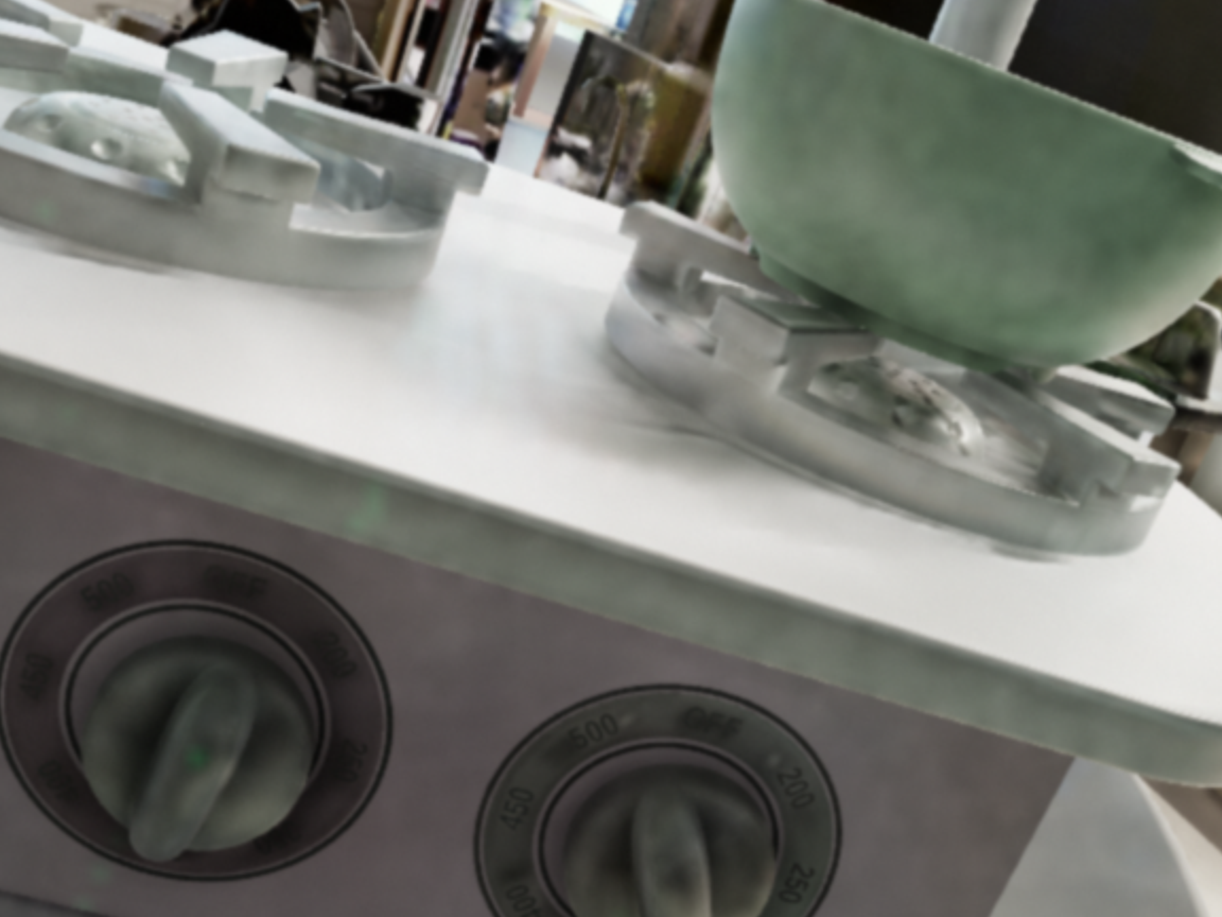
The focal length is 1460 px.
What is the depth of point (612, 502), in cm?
22.3
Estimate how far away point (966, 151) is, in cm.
26.1
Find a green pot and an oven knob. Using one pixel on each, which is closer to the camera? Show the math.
Green pot: at (1027, 226), depth: about 26.5 cm
Oven knob: at (713, 860), depth: about 22.5 cm
Comparison: 22.5 < 26.5
Answer: oven knob
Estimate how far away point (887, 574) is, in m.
0.238
